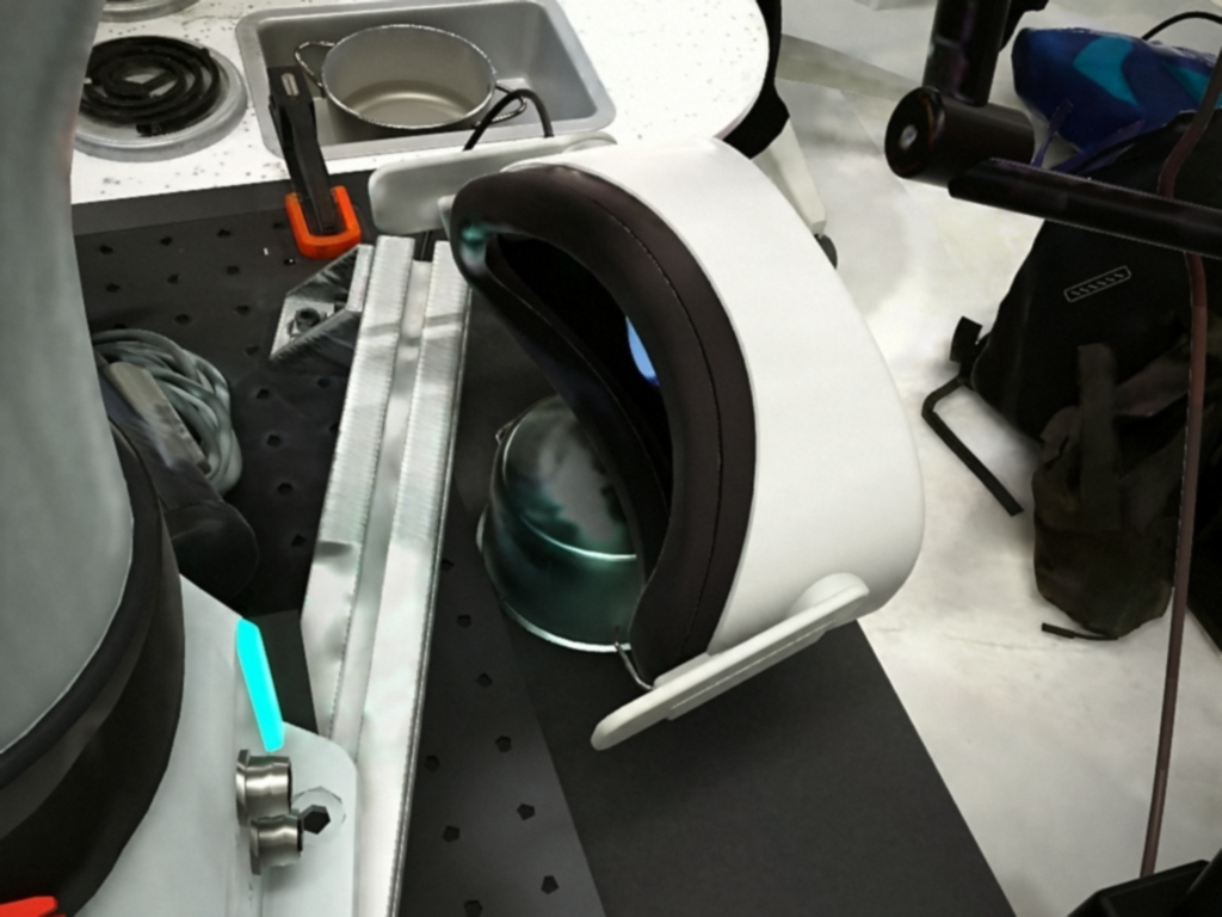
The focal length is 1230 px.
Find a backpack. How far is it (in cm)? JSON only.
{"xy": [1121, 540], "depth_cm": 132.8}
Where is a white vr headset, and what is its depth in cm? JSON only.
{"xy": [659, 325], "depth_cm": 34.9}
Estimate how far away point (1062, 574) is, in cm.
133.6
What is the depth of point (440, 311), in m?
0.486
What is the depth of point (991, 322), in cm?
165.8
